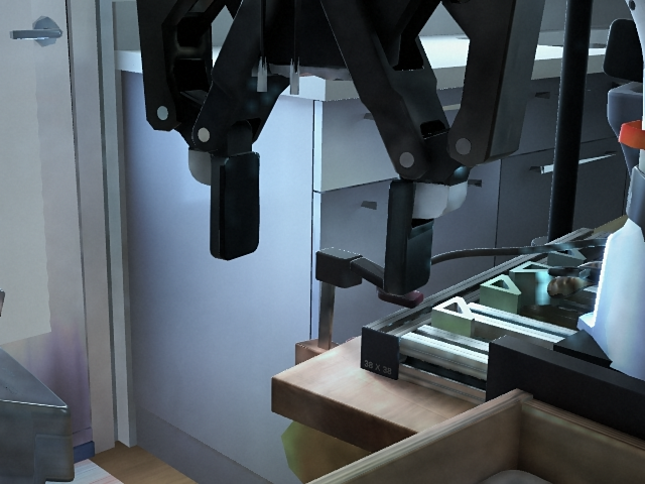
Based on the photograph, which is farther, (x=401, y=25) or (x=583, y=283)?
(x=583, y=283)

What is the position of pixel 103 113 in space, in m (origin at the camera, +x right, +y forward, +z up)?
(-0.471, 2.100, 0.276)

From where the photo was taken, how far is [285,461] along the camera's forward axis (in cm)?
186.8

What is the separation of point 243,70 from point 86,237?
1.848 meters

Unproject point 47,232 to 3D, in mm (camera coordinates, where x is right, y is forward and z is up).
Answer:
(-575, 2047, 20)

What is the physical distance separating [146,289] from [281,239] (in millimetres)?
492

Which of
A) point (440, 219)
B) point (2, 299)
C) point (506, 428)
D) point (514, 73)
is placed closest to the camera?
point (514, 73)

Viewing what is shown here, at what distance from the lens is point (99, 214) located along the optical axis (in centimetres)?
211.6

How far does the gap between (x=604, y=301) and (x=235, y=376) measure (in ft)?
4.210

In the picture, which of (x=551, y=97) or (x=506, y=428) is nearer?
(x=506, y=428)

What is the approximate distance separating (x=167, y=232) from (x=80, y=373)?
1.340 feet

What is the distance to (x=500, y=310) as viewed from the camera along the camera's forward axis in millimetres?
864

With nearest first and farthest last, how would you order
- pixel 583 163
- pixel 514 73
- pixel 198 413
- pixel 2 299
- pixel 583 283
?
1. pixel 514 73
2. pixel 2 299
3. pixel 583 283
4. pixel 198 413
5. pixel 583 163

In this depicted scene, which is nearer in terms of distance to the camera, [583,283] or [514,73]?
[514,73]

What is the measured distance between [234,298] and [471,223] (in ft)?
1.647

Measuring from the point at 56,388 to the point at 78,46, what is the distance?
73.9 cm

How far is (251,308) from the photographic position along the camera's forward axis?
1863 mm

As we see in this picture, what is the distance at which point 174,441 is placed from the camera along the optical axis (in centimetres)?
216.1

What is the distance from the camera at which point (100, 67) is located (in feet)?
6.799

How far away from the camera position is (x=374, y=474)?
501mm

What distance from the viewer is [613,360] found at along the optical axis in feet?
2.320

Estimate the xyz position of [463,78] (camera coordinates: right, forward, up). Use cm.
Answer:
(26.3, 182.9, 30.7)

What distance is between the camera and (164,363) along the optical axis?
212.6 centimetres
